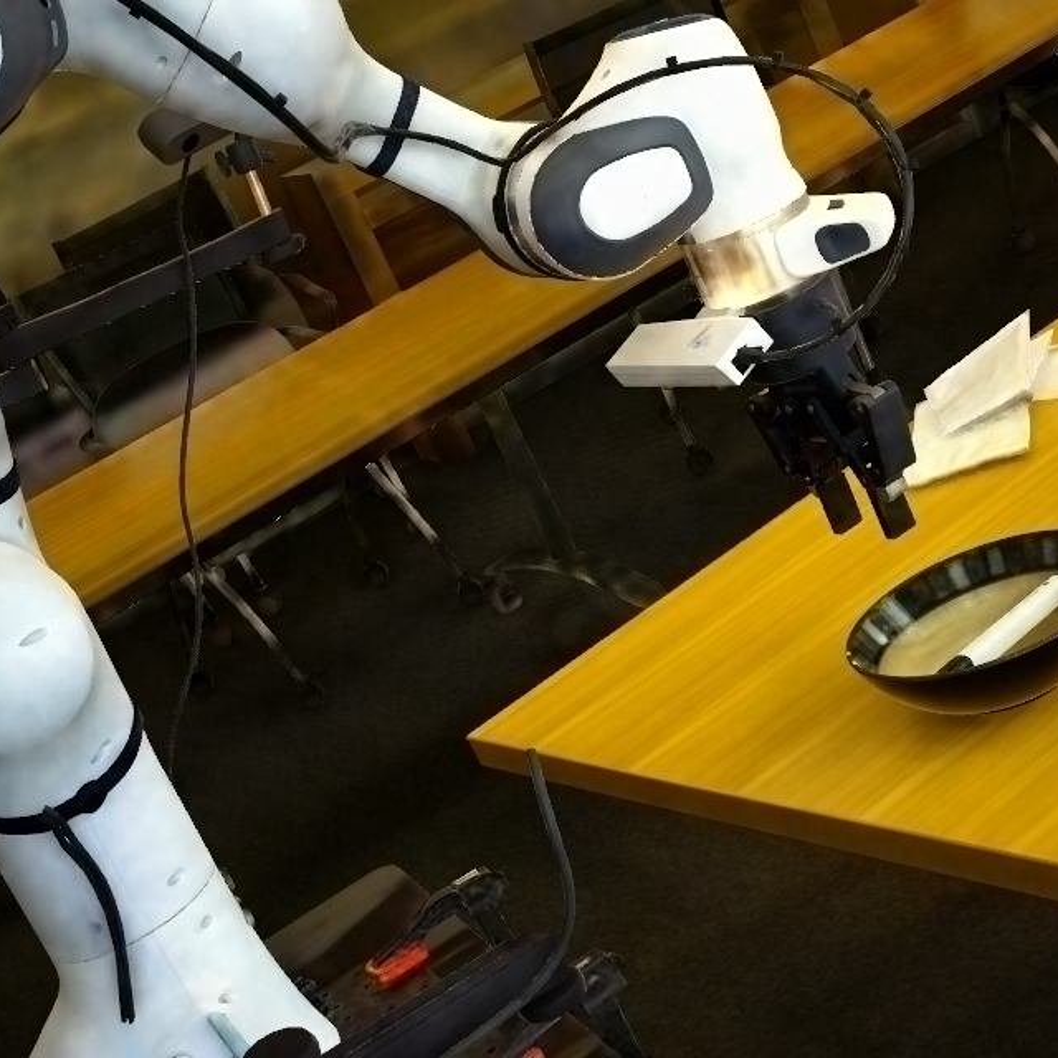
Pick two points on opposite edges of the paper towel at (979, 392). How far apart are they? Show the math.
True size ≈ 13.7 cm
Edges: (939, 424), (1051, 339)
Apparent size = √((1051 − 939)² + (424 − 339)²) = 141 px
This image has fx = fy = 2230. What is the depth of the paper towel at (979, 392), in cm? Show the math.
Depth = focal length × true size / apparent size = 2230 × 13.7 / 141 = 216.7 cm
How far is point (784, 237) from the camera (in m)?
1.360
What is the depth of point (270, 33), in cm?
123.7
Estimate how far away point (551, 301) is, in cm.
330.0
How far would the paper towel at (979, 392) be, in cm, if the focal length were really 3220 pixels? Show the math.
Depth = focal length × true size / apparent size = 3220 × 13.7 / 141 = 312.9 cm
